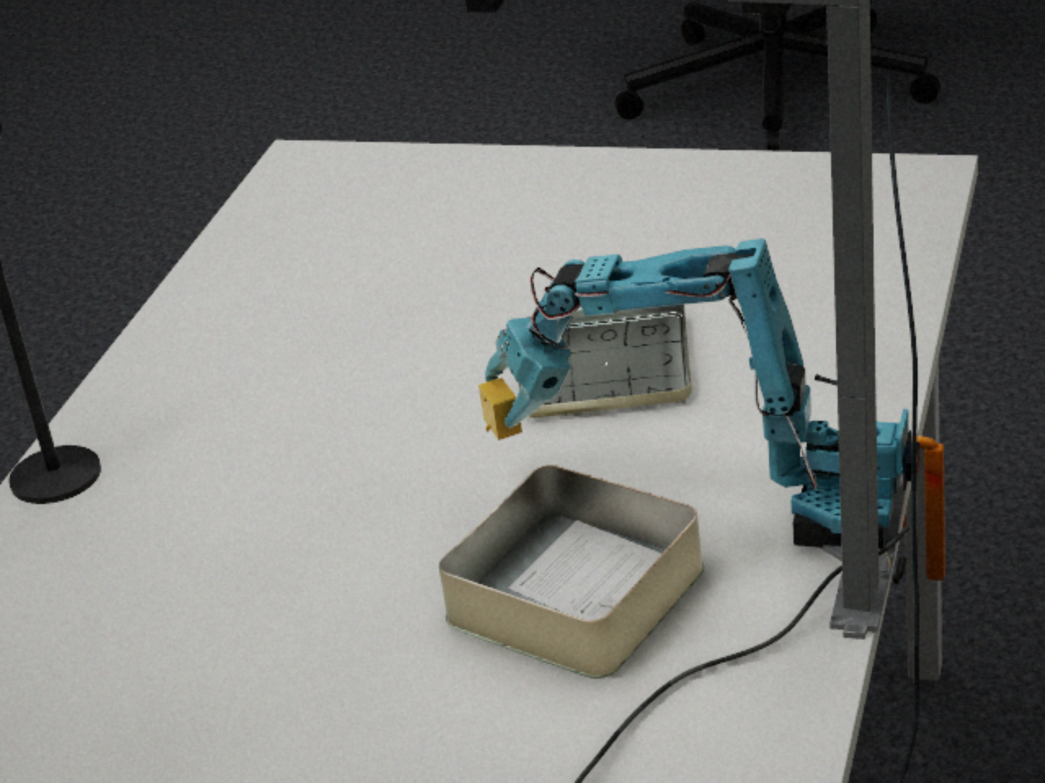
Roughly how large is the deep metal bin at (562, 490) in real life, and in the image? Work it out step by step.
Physical size: about 19.0 cm
Edge pixels: (468, 534), (675, 603)
Size in the image = sqrt((675 - 468)^2 + (603 - 534)^2) = 218 px
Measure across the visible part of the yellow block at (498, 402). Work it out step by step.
Physical size: about 5.5 cm
Edge pixels: (494, 380), (505, 438)
Size in the image = sqrt((505 - 494)^2 + (438 - 380)^2) = 59 px
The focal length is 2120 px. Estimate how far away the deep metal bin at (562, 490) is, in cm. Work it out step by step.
Depth = focal length * physical size / size in the image = 2120 * 19.0 / 218 = 184.8 cm
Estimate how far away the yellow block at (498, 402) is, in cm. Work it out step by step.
Depth = focal length * physical size / size in the image = 2120 * 5.5 / 59 = 197.6 cm
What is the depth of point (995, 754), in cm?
266.0
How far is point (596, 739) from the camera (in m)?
1.682
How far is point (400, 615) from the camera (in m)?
1.843
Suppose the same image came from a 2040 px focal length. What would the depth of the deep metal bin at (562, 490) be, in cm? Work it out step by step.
Depth = focal length * physical size / size in the image = 2040 * 19.0 / 218 = 177.8 cm
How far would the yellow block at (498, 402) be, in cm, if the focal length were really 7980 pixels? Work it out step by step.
Depth = focal length * physical size / size in the image = 7980 * 5.5 / 59 = 743.9 cm
